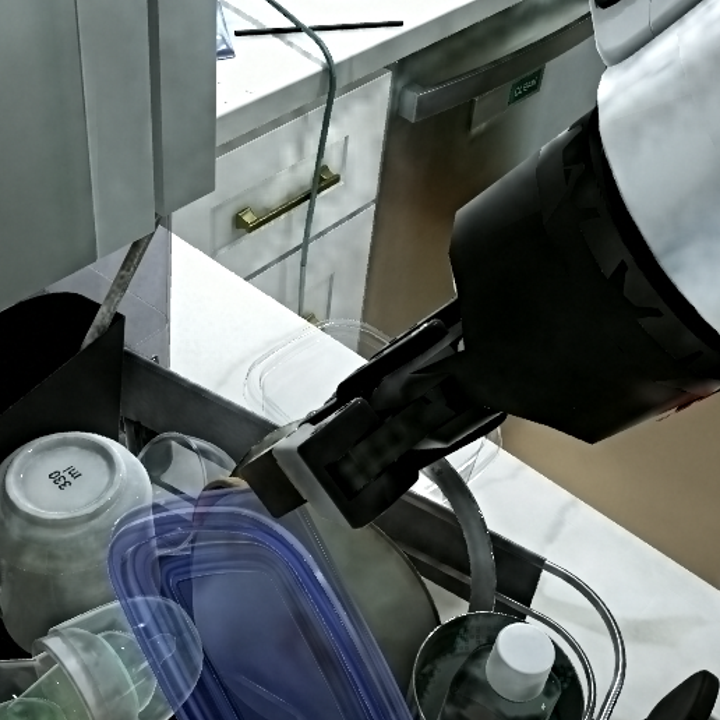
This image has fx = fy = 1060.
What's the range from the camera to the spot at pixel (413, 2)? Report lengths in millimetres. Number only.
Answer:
1265
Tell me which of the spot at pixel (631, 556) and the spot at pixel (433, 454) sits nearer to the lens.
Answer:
spot at pixel (433, 454)
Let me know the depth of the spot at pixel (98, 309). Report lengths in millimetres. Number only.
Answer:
562
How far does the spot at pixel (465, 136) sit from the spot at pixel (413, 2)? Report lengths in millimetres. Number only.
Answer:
286
